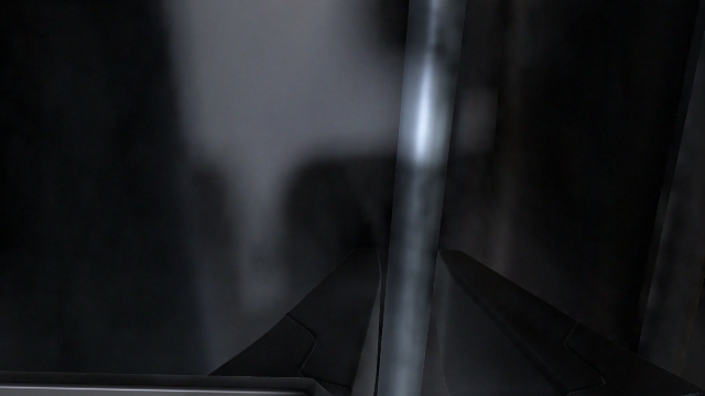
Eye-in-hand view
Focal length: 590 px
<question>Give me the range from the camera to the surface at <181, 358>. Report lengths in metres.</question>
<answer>Around 0.104 m.</answer>
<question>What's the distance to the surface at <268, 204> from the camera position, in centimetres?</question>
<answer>9.8 cm, roughly.</answer>
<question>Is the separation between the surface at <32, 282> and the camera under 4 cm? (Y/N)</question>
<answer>N.</answer>
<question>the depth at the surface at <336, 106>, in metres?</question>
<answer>The surface at <336, 106> sits about 0.096 m away.</answer>
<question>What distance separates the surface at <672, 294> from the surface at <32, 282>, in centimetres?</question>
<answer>They're about 8.9 cm apart.</answer>
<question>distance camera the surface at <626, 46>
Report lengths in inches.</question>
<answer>3.1 in, roughly.</answer>
